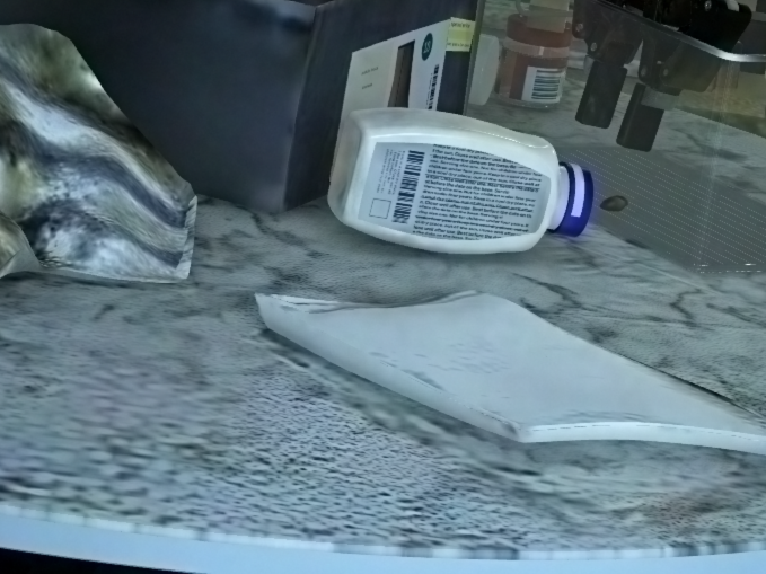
longest extent of the white bottle near (373, 183) (m): 0.13
the white bottle near (373, 183) grasp width (m): 0.07
the flat white rectangle near (473, 380) distance from viewpoint (m): 1.62
the white bottle near (373, 183) z distance from camera (m): 1.85
